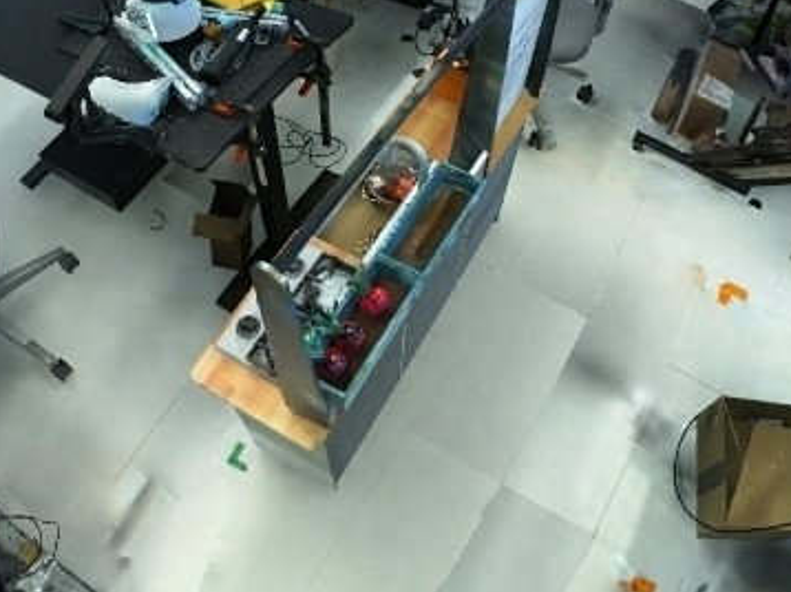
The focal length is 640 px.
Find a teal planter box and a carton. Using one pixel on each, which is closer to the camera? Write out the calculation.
Teal planter box: pixel (429, 235), depth ≈ 121.2 cm
Carton: pixel (237, 197), depth ≈ 189.4 cm
Comparison: 121.2 < 189.4
Answer: teal planter box
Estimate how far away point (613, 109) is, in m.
2.451
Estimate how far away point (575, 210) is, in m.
2.168
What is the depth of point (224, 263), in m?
1.951
